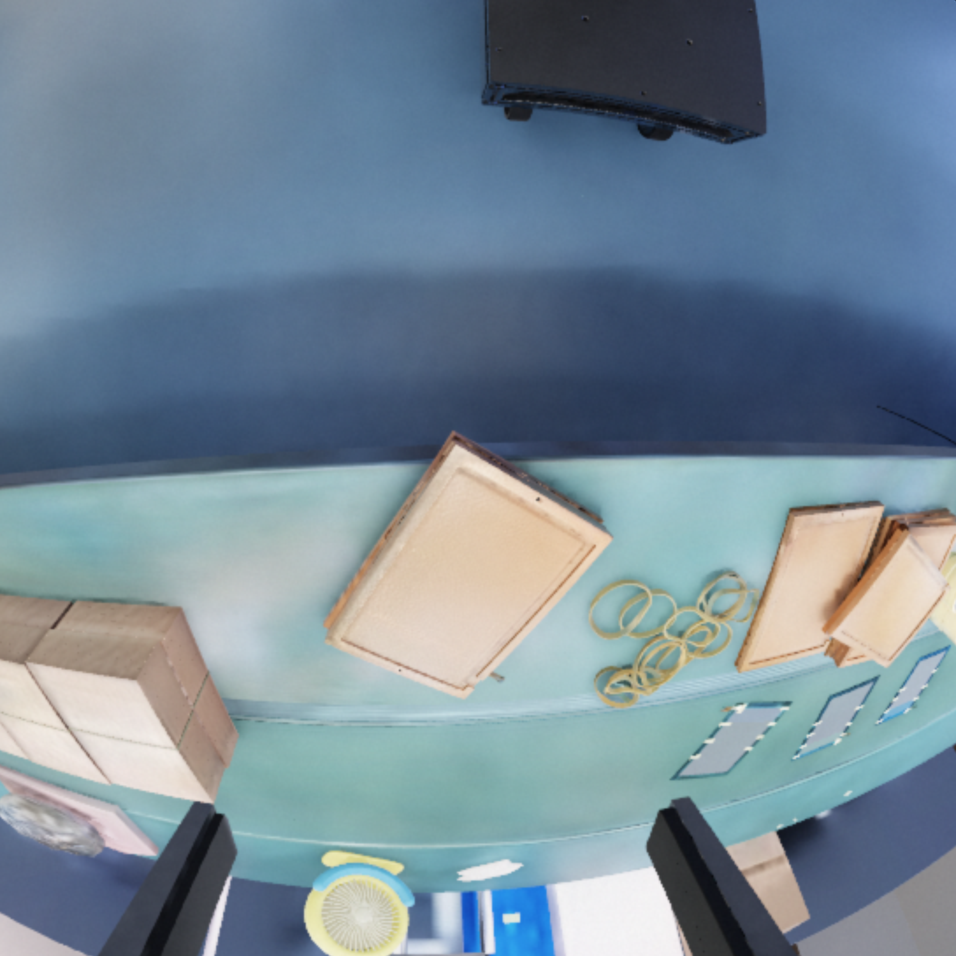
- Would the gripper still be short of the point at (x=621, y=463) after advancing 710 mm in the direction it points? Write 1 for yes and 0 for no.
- 0
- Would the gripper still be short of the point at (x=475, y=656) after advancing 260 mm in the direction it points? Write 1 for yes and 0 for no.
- 1
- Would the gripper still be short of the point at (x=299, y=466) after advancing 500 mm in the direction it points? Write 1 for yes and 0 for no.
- 0
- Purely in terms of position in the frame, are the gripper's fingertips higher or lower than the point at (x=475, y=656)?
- lower
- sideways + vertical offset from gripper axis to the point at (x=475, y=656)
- right: 44 mm / down: 175 mm
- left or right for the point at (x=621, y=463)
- right
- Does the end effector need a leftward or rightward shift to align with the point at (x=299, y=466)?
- left
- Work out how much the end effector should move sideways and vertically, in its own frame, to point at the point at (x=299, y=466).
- left: 122 mm / up: 24 mm
